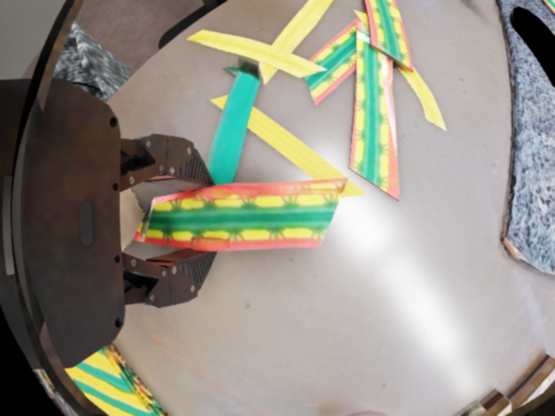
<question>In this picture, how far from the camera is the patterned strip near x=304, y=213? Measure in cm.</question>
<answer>19.5cm</answer>
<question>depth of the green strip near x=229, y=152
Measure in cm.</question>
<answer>24.3cm</answer>
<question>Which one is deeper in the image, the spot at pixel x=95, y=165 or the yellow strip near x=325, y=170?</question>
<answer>the yellow strip near x=325, y=170</answer>
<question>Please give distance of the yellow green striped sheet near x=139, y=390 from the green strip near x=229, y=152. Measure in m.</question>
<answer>0.336m</answer>
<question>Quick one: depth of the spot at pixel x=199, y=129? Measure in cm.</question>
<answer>25.2cm</answer>
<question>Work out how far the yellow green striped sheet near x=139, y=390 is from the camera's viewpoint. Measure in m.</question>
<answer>0.238m</answer>
